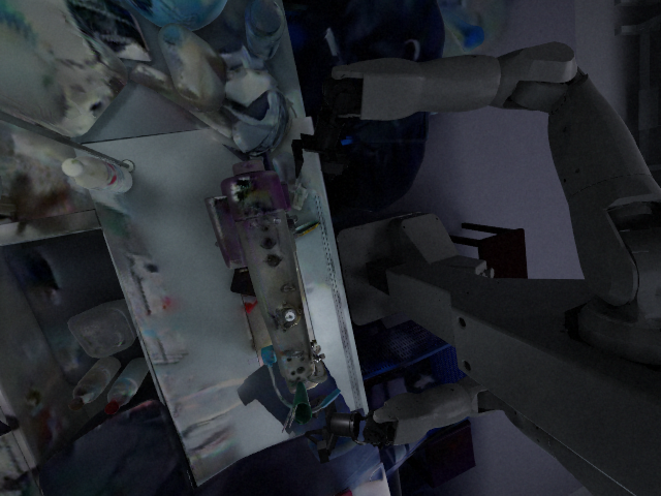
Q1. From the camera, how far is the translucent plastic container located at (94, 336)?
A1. It's roughly 69.1 cm from the lens.

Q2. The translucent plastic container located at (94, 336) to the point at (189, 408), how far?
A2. Around 32.1 cm, point to point.

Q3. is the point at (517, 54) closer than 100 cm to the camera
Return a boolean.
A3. true

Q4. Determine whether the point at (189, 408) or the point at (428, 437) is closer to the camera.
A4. The point at (189, 408) is closest.

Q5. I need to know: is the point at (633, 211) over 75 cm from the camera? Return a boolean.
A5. false

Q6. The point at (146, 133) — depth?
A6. Looks like 70.8 cm.

